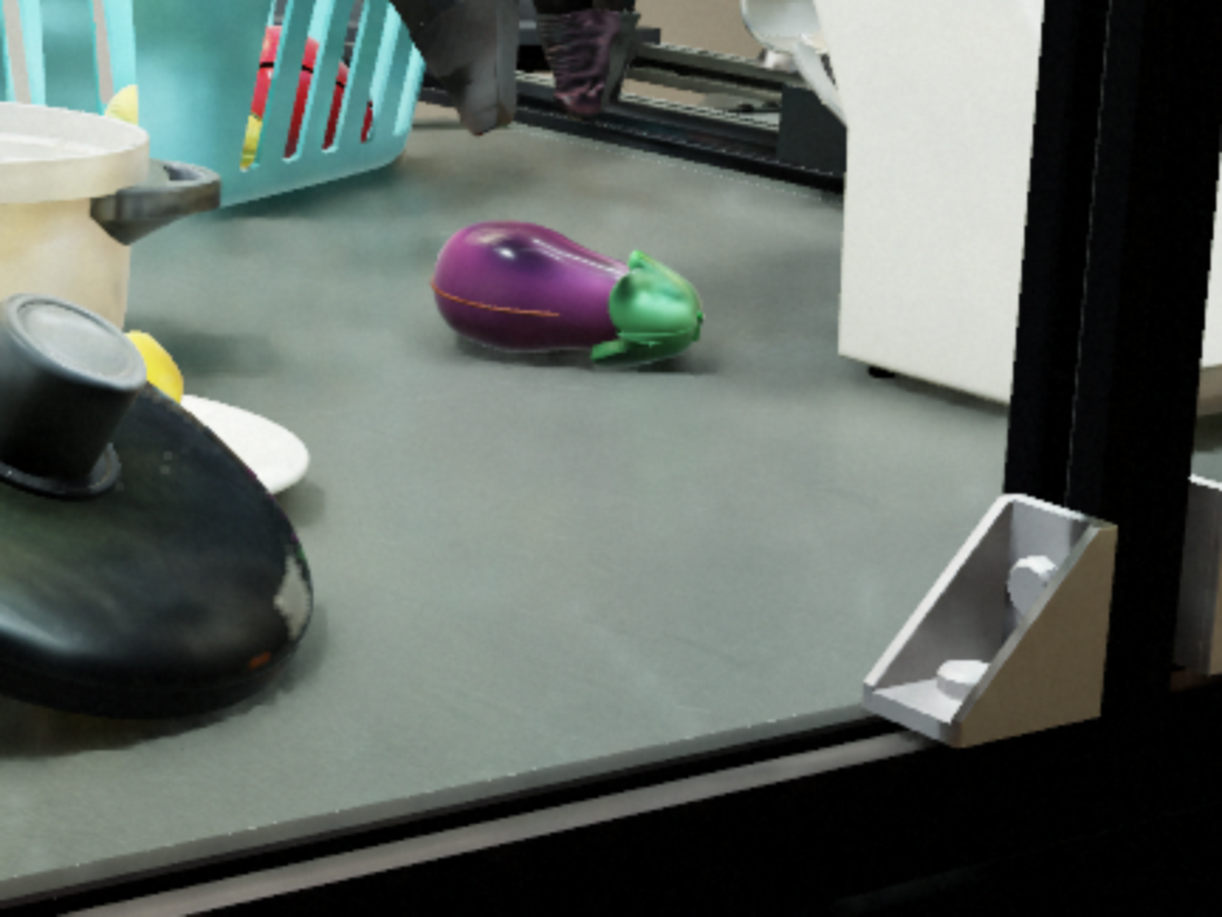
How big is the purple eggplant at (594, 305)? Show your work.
Actual span ≈ 7.2 cm
Endpoints: (434, 266), (700, 332)
Span in the image = sqrt((700 - 434)^2 + (332 - 266)^2) = 274 px
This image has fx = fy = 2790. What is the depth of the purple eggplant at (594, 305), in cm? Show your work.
Depth = focal length * actual span / span in the image = 2790 * 7.2 / 274 = 73.3 cm
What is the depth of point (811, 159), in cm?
103.4
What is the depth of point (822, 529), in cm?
57.2
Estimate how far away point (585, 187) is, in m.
1.05
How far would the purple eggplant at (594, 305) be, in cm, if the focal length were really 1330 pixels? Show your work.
Depth = focal length * actual span / span in the image = 1330 * 7.2 / 274 = 34.9 cm
